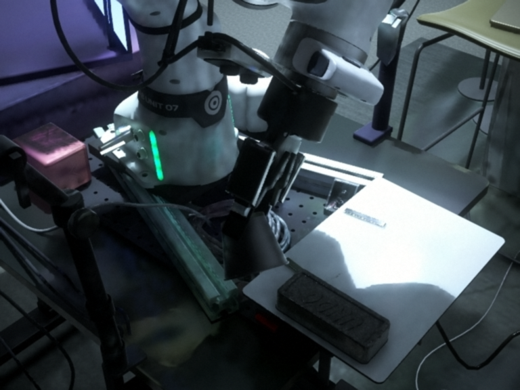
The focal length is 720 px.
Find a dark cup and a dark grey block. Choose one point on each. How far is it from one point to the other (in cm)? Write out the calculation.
Dark cup: at (261, 237), depth ≈ 74.3 cm
Dark grey block: at (360, 330), depth ≈ 77.8 cm
Difference across the image ≈ 14.9 cm
Depth difference = 77.8 - 74.3 = 3.5 cm
Straight-line distance = √(difference across the image² + depth difference²) = √(14.9² + 3.5²) = 15.3 cm
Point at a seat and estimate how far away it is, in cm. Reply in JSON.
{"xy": [471, 19], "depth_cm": 163.0}
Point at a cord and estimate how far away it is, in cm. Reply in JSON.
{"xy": [11, 244], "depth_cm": 98.5}
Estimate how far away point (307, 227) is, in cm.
101.8
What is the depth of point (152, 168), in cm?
103.0
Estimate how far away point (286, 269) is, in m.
0.89
